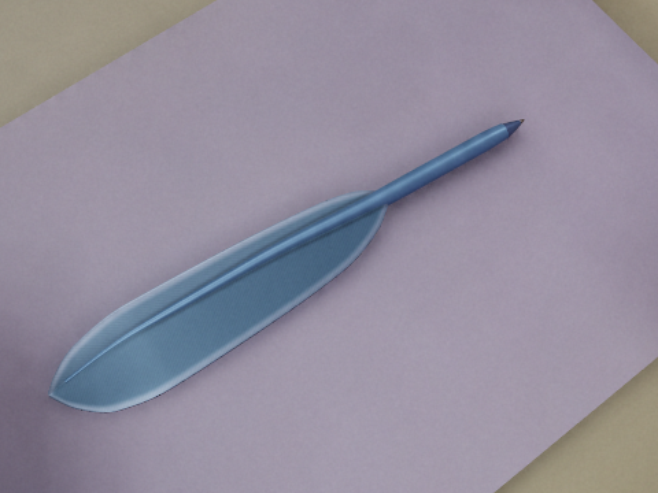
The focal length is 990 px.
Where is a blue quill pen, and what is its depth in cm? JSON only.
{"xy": [244, 273], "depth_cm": 31.5}
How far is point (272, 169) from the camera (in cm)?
33.7
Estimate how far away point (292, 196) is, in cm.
33.3
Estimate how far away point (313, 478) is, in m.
0.294
